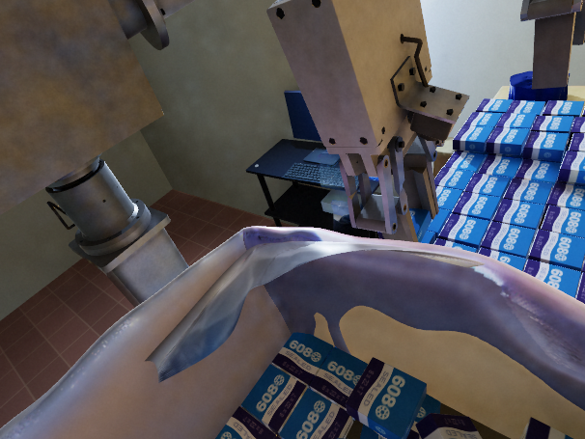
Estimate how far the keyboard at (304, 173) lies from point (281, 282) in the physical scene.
Approx. 162.7 cm.
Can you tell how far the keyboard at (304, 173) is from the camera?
Approx. 183.8 cm.
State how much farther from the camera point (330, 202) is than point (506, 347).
Approx. 191.0 cm.
